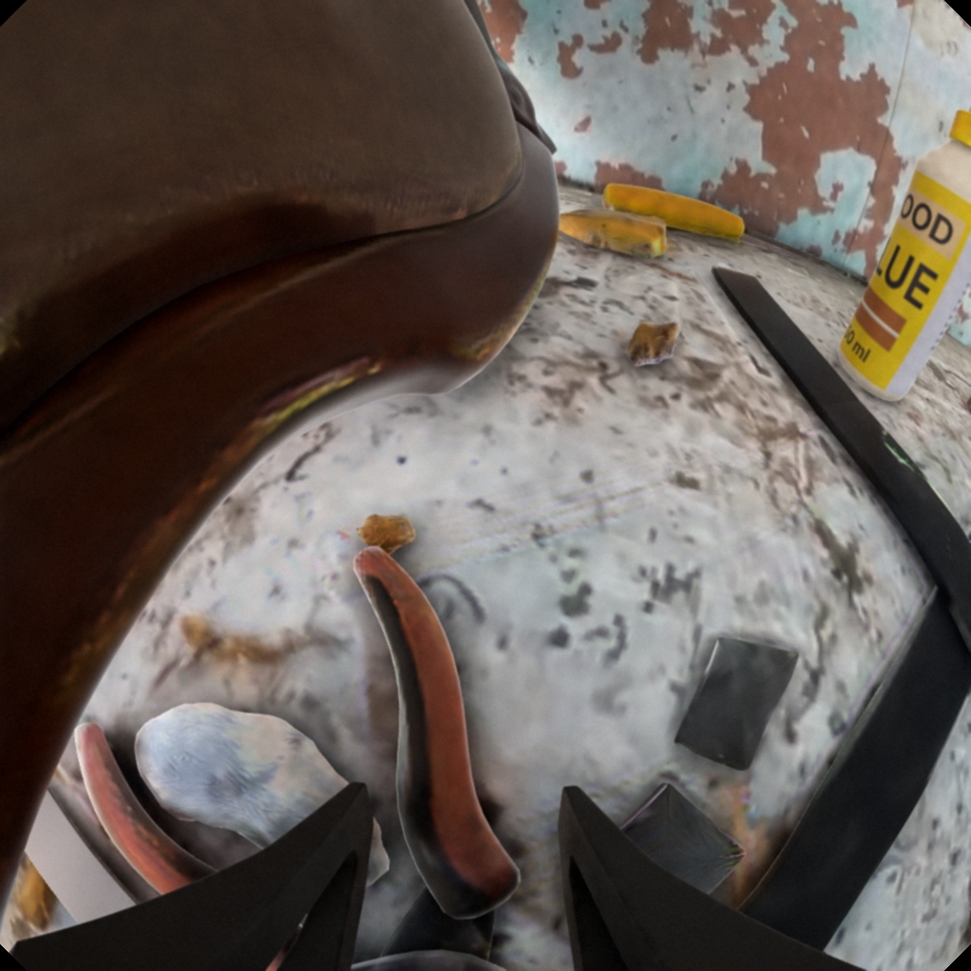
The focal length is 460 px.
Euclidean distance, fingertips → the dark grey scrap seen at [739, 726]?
The gap between the jaw tips and the dark grey scrap seen at [739, 726] is about 7.7 cm.
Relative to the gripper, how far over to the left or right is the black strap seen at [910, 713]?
The TCP must translate sideways to align with the black strap seen at [910, 713], by 14.5 cm right.
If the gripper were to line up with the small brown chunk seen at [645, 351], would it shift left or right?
To center on the small brown chunk seen at [645, 351], the arm must translate right.
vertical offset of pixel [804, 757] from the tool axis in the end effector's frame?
The TCP, moving up or down in the tool frame to center on pixel [804, 757], needs to go 1.5 cm down.
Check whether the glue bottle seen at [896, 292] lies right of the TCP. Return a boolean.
true
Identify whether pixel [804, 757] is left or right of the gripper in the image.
The lateral correction needed for pixel [804, 757] is to the right.
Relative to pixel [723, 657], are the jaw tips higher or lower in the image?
The jaw tips are lower in the image.
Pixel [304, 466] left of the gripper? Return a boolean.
true
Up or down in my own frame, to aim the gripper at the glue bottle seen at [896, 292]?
In the tool frame, pointing straight at the glue bottle seen at [896, 292] requires the gripper to move up.
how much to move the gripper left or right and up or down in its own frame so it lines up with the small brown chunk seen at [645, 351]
To center the small brown chunk seen at [645, 351] on the tool axis, the gripper moves 7.6 cm right and 11.0 cm up.
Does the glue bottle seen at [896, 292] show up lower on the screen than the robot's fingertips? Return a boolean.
False.
